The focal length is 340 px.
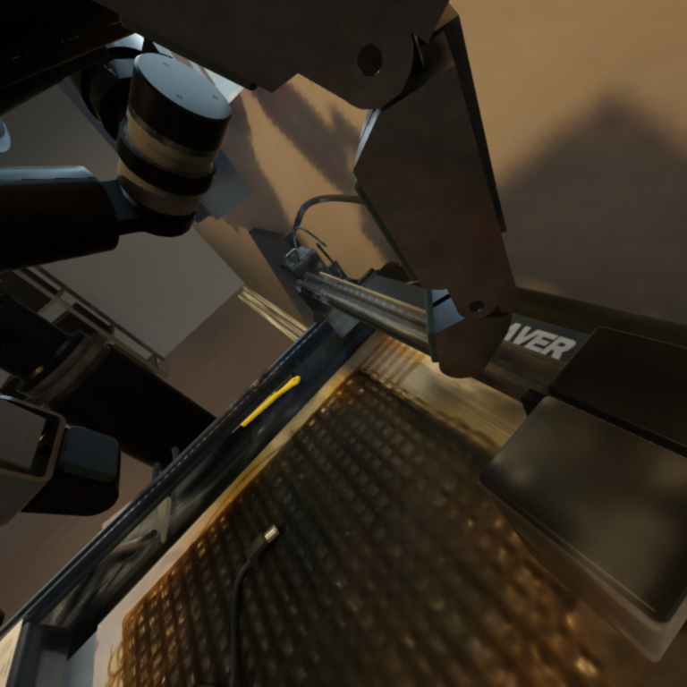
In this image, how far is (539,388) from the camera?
17.3cm

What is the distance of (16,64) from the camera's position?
0.212 ft

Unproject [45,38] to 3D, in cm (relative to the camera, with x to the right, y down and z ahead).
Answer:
(-6.2, -6.3, 7.0)

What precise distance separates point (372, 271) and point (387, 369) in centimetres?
14.3

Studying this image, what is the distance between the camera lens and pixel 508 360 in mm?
195

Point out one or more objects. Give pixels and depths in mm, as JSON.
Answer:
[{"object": "long thin cable", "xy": [261, 537], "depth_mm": 333}, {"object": "thick curved cord", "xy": [302, 209], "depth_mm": 396}]

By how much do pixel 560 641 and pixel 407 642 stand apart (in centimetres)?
9.4

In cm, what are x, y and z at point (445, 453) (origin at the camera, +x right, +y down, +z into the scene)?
(9.1, 9.9, 30.2)

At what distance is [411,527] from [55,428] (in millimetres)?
252

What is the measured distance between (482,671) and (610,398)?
0.19m

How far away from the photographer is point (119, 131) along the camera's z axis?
0.28 metres

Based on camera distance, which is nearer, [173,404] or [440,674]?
[440,674]

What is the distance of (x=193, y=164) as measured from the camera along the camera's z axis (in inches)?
11.76

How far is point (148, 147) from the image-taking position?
0.922 ft

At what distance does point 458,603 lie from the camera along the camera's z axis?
0.752ft

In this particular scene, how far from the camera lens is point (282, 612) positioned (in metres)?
0.29

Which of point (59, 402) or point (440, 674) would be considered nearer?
point (440, 674)

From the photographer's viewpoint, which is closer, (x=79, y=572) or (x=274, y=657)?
(x=274, y=657)
